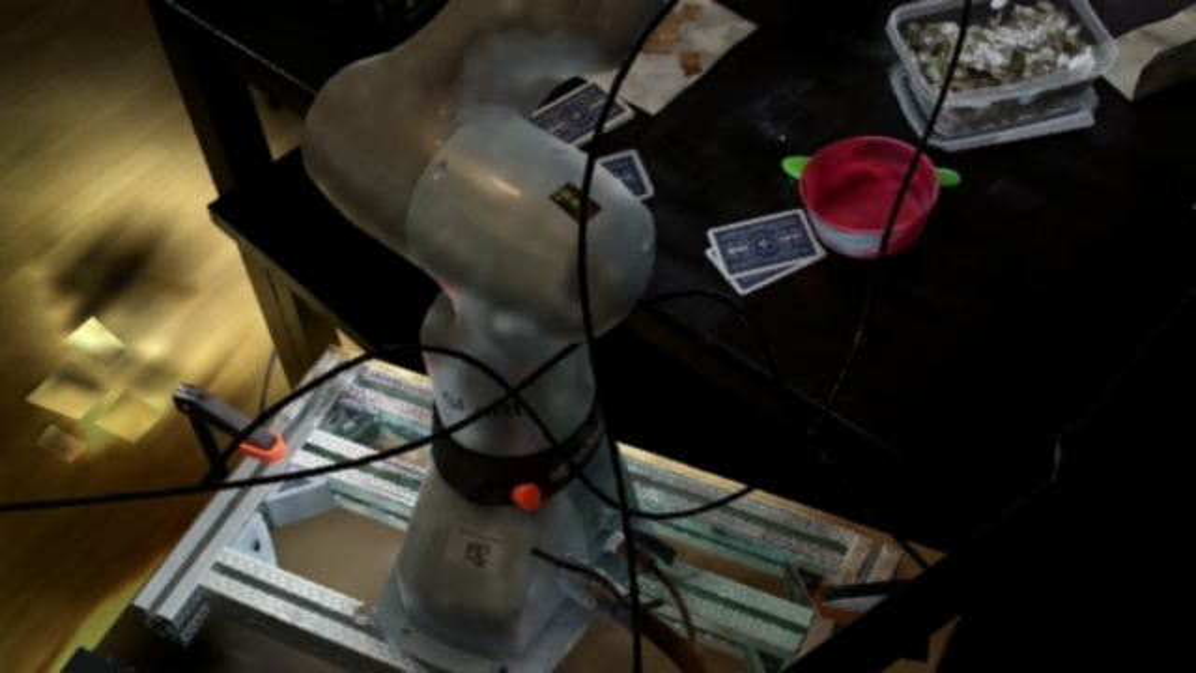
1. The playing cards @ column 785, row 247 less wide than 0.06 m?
No.
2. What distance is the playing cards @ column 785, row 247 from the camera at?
1.50 m.
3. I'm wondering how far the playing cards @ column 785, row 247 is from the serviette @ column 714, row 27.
0.31 m.
